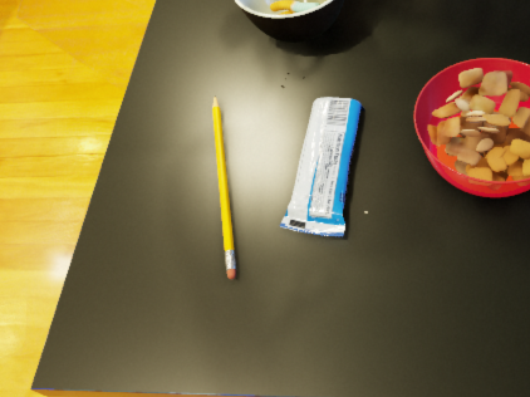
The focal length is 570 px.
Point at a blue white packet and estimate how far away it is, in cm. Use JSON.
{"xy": [317, 192], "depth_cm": 44.5}
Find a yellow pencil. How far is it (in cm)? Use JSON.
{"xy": [225, 226], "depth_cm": 44.5}
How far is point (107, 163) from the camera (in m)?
0.508
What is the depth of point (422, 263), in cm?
41.4
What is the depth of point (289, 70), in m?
0.548
